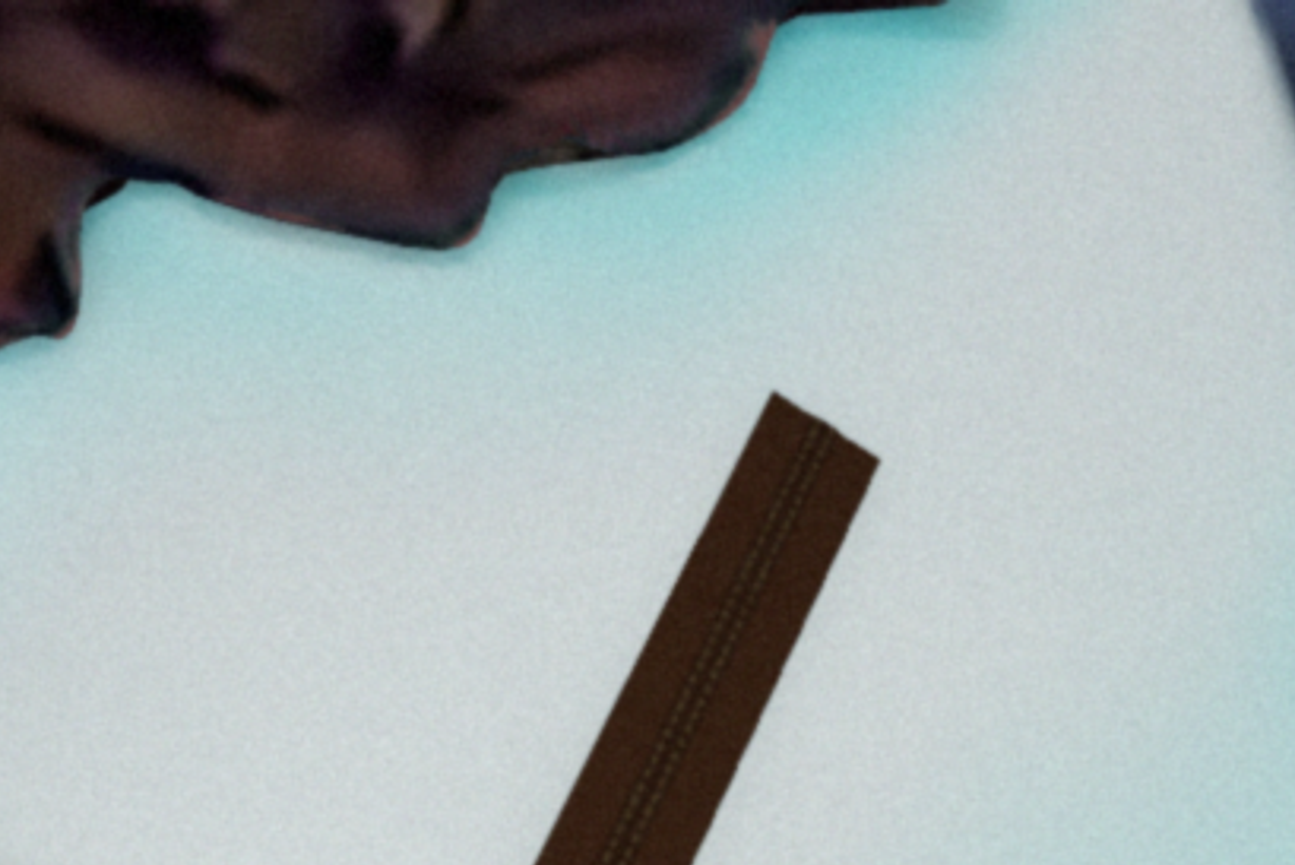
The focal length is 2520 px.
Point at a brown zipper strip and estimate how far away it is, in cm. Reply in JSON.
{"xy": [726, 600], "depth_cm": 48.3}
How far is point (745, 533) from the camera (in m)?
0.49
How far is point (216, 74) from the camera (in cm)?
52.3
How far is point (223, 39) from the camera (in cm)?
52.2
